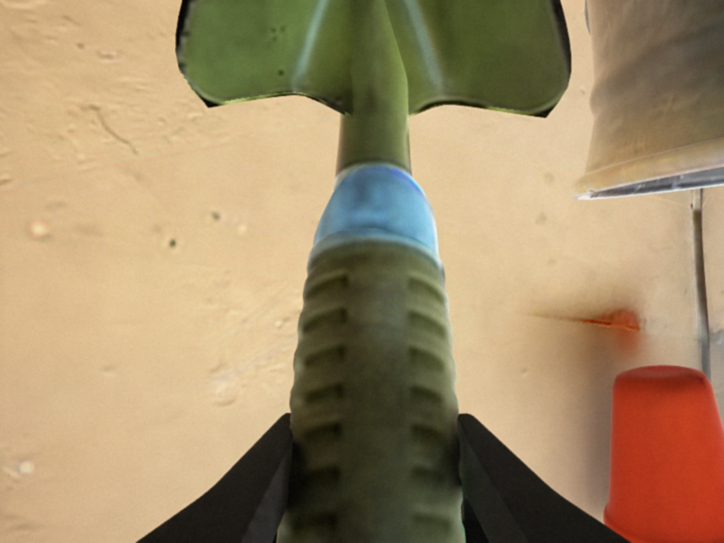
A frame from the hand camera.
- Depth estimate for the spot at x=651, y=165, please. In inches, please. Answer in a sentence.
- The z-distance from the camera to the spot at x=651, y=165 is 6.0 in.
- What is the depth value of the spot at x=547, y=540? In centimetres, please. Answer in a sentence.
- The spot at x=547, y=540 is at a depth of 6.6 cm.
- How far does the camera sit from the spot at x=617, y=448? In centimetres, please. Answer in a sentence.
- From the viewpoint of this photo, the spot at x=617, y=448 is 51.0 cm away.
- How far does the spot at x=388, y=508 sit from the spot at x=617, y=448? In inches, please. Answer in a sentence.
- A string stretched from the spot at x=617, y=448 to the spot at x=388, y=508 would measure 19.0 in.
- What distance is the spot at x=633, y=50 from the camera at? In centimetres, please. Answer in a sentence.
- From the viewpoint of this photo, the spot at x=633, y=50 is 16.9 cm away.
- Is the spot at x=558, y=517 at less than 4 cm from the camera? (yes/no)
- No.
